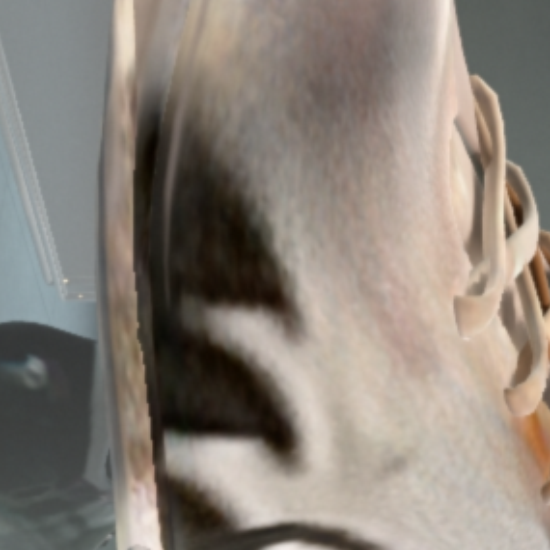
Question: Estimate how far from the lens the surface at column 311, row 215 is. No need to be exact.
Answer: 0.10 m

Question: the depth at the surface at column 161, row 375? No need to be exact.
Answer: 0.11 m

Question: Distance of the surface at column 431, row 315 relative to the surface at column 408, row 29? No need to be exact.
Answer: 0.03 m

